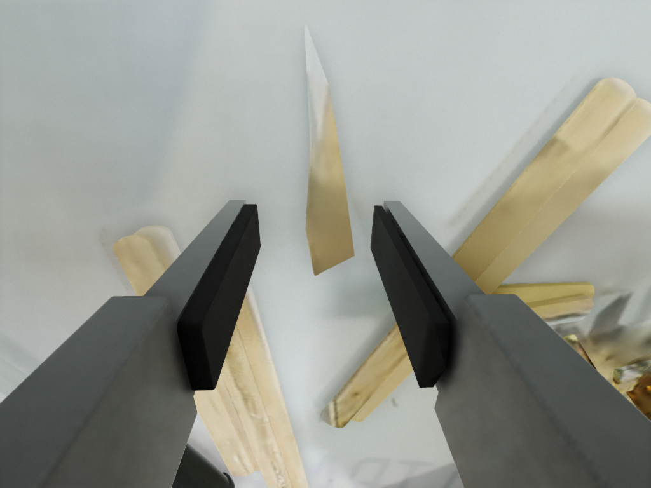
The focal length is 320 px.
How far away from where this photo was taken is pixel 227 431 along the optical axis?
0.130 m

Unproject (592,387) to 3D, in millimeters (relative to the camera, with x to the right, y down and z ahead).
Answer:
(22, 12, 26)

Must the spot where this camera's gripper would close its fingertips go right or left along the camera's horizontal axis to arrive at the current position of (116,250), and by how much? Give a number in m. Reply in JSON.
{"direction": "left", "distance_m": 0.058}

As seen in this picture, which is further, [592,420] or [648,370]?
[648,370]

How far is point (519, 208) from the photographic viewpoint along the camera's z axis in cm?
9.1

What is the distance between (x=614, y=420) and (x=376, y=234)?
0.056m

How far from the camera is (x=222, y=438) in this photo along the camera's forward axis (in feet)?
0.434

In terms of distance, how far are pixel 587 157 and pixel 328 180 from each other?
7.0 centimetres

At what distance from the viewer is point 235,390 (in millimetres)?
120

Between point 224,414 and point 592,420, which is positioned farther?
point 224,414

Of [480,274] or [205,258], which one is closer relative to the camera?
[205,258]

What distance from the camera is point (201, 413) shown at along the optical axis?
0.125 m

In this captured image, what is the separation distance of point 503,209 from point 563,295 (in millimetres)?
45

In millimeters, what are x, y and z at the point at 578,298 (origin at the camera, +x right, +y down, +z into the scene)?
(85, 19, 106)

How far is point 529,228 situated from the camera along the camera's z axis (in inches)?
3.71

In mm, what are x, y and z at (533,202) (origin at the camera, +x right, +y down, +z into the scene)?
(59, -12, 90)

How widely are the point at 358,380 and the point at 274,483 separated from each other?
0.259ft

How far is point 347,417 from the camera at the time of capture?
123mm

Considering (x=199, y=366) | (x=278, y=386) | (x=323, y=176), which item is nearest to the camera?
(x=199, y=366)

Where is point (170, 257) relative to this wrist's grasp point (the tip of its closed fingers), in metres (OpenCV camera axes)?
(-0.044, 0.009, 0.013)

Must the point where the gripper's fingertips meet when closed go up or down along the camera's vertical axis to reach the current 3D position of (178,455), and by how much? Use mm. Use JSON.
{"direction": "down", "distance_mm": 31}

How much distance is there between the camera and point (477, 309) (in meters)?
0.036

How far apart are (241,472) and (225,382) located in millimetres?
59

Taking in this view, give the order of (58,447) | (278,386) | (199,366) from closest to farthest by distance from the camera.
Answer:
1. (58,447)
2. (199,366)
3. (278,386)

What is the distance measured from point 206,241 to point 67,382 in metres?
0.034

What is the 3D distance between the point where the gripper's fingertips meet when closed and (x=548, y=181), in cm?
6.6

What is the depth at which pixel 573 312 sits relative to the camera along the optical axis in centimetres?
10.9
